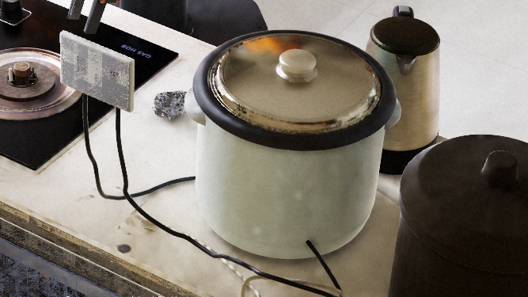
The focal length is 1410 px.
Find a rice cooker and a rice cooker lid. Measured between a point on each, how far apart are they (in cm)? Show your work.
Rice cooker: pixel (267, 213), depth ≈ 206.9 cm
Rice cooker lid: pixel (312, 67), depth ≈ 207.6 cm
Offset in the image plane ≈ 22.3 cm
Depth offset = 207.6 − 206.9 = 0.7 cm
Total distance = √(offset in the image plane² + depth offset²) = √(22.3² + 0.7²) = 22.3 cm
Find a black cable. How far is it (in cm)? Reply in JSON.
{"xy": [96, 166], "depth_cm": 206.5}
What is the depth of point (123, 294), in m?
2.104
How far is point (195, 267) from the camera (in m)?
2.108
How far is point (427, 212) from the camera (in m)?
1.871
